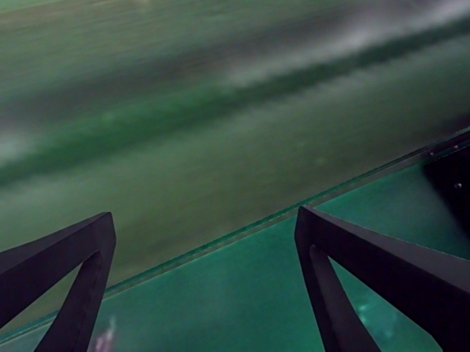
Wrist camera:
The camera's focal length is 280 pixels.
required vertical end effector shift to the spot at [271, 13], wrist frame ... Up 8.2cm.
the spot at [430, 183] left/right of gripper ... Right.
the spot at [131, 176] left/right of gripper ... Left.
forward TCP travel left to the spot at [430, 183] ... 10.8cm.
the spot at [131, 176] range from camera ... 20.0cm.
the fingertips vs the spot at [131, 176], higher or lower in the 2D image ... Lower.
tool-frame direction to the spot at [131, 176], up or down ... Down.
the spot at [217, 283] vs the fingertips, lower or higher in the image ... Lower.
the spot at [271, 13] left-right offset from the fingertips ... Right 6.4cm.
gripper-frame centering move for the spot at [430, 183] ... Right 17.7cm; down 4.1cm.
